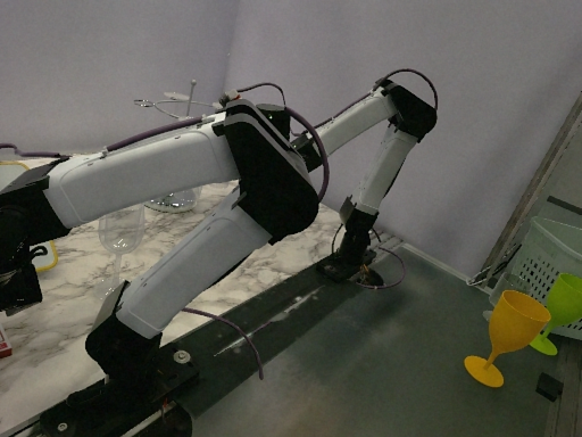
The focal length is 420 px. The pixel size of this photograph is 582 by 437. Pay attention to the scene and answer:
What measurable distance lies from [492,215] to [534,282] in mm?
194

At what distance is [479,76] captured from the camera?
1.062 meters

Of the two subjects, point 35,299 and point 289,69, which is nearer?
point 35,299

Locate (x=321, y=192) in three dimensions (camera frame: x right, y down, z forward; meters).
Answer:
(0.032, -0.027, 0.454)

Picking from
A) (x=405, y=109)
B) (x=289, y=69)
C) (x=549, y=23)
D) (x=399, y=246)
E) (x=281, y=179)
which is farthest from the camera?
(x=289, y=69)

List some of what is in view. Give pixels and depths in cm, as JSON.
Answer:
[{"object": "yellow-orange goblet", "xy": [515, 312], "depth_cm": 73.0}]

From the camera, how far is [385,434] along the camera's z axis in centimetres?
63.6

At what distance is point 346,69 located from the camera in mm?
1264

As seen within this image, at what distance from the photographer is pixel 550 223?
112.4 centimetres

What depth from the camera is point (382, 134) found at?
48.90 inches

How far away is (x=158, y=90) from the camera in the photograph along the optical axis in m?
1.343

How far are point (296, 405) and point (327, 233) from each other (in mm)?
597

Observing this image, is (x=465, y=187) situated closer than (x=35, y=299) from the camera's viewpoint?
No

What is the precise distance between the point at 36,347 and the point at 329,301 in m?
0.531

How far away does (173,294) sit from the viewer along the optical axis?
465 mm

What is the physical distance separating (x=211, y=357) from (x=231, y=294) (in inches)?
6.75

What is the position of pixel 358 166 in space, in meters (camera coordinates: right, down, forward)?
(0.209, -0.160, 1.309)

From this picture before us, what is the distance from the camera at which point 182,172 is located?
1.310ft
